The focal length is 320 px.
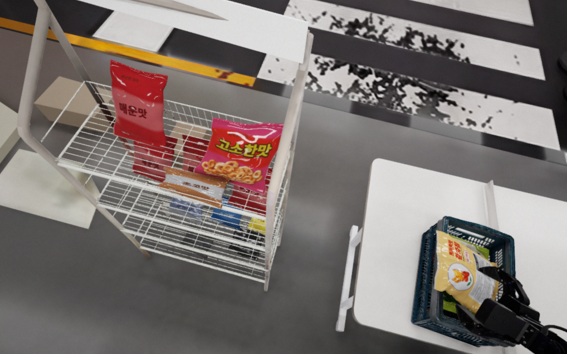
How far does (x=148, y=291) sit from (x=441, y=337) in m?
1.363

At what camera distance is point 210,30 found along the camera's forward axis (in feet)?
2.338

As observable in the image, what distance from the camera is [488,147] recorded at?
223.1cm

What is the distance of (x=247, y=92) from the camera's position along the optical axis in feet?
7.688

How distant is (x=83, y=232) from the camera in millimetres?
1763

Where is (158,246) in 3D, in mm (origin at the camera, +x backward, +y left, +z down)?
(-1751, 691, 383)

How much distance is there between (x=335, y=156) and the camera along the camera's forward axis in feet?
6.933

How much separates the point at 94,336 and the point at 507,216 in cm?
186.0

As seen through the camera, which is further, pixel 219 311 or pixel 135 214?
pixel 219 311

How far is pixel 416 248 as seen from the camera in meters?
1.053

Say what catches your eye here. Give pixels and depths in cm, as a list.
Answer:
- red snack bag [132, 105]: 91.1 cm
- wire rack [250, 35]: 68.8 cm
- brown white packet [182, 181]: 90.3 cm
- white divider strip [488, 210]: 113.0 cm
- dark blue crate [427, 245]: 101.9 cm
- pink snack bag [249, 150]: 85.4 cm

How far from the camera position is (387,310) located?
95.4 cm

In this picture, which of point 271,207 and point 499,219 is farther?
point 499,219

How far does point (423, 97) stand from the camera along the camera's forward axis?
243.1 centimetres

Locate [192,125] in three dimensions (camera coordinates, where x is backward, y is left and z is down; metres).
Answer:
(-1.030, 0.294, -0.168)

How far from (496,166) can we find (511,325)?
1.924 m

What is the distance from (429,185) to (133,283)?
150.0 centimetres

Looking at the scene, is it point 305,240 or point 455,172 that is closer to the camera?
point 305,240
